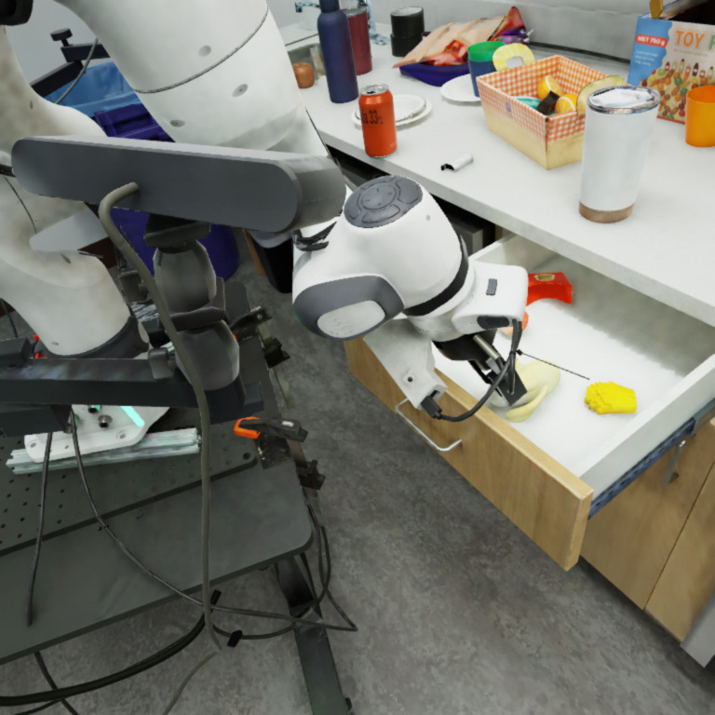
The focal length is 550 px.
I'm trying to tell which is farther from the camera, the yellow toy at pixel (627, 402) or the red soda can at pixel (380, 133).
the red soda can

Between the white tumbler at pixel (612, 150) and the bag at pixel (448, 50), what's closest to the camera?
the white tumbler

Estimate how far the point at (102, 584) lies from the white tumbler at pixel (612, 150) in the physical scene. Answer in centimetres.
83.6 centimetres

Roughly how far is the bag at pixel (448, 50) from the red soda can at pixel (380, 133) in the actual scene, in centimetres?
46.6 centimetres

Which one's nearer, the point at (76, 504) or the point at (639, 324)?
the point at (76, 504)

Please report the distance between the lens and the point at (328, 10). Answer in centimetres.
122.7 centimetres

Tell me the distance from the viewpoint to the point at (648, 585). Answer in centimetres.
107.2 centimetres

